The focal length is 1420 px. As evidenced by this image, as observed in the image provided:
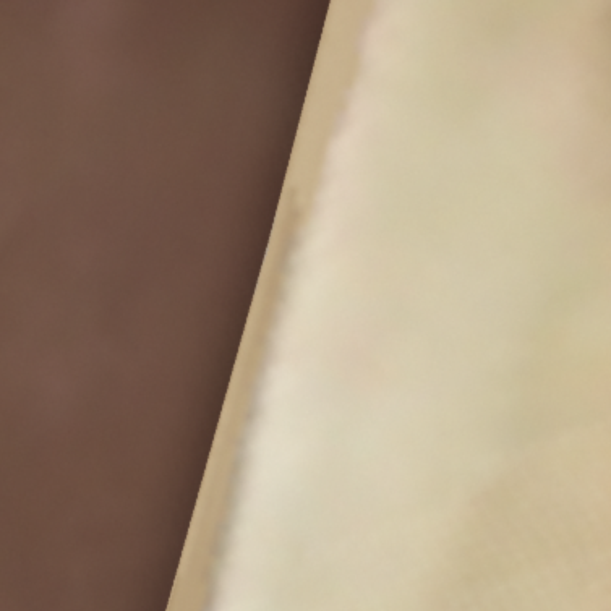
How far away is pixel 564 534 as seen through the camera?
0.388ft

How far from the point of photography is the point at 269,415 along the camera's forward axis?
0.121 metres

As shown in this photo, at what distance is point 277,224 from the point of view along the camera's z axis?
121 millimetres

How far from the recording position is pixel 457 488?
0.391 ft

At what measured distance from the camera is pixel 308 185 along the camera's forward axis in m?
0.120

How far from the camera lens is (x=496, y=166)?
11.8cm

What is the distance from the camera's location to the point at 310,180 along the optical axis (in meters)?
0.120

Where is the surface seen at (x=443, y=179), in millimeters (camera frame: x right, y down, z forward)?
(12, -11, 118)

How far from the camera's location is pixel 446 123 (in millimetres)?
118

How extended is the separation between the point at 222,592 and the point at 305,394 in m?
0.018

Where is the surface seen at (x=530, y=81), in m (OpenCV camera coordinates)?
(0.019, -0.019, 0.117)

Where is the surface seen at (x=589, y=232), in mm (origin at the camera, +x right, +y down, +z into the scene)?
(23, -6, 117)

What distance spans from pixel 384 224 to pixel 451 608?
0.107 ft

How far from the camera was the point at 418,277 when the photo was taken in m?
0.119
